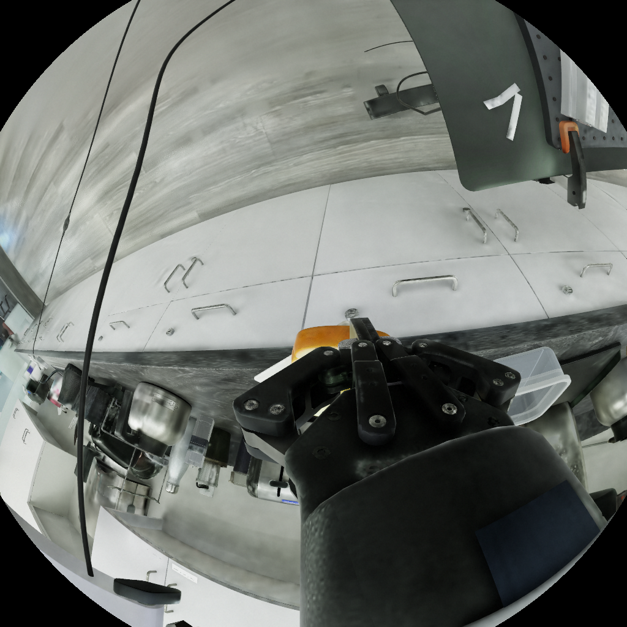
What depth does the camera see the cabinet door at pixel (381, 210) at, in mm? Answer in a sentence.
The camera is 598 millimeters from the cabinet door at pixel (381, 210).
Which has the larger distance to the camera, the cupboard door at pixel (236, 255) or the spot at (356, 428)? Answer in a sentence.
I'd go with the cupboard door at pixel (236, 255).
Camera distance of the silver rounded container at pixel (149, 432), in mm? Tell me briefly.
Close to 446 millimeters.
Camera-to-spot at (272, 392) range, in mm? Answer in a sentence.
The depth is 91 millimeters.
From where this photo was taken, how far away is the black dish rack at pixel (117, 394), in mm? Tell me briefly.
Depth: 587 millimeters.
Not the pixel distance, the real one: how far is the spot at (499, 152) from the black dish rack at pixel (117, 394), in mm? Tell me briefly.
Approximately 1015 millimeters.
